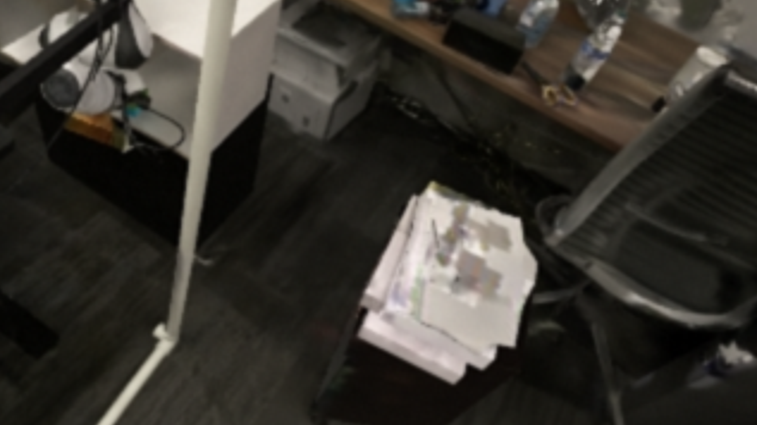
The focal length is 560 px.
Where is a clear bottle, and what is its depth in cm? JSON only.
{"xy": [543, 10], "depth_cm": 134.0}
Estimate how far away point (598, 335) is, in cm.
167.3
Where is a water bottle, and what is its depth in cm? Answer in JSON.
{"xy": [602, 48], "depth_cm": 125.1}
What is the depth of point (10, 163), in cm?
184.3
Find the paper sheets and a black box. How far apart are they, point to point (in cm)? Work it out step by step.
Paper sheets: pixel (493, 266), depth ≈ 107.7 cm
Black box: pixel (497, 39), depth ≈ 128.7 cm
Difference across the image ≈ 49.4 cm
Depth difference = 128.7 − 107.7 = 21.0 cm
Distance = √(difference across the image² + depth difference²) = √(49.4² + 21.0²) = 53.7 cm
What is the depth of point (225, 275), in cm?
173.0
